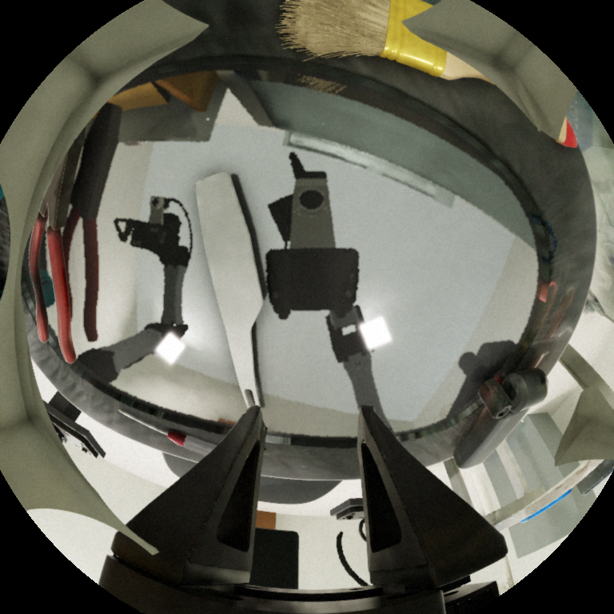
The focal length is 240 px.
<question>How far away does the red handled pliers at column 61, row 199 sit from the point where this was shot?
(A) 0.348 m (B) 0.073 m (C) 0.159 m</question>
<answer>B</answer>
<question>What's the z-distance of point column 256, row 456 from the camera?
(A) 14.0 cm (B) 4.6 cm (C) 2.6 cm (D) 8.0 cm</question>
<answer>D</answer>
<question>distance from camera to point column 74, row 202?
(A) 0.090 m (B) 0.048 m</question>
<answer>A</answer>
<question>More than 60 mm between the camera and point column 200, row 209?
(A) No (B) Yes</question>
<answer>B</answer>
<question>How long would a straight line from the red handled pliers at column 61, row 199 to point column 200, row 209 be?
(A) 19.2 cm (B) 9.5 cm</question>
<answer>B</answer>
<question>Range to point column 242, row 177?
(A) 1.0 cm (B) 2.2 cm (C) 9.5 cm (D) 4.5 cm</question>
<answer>C</answer>
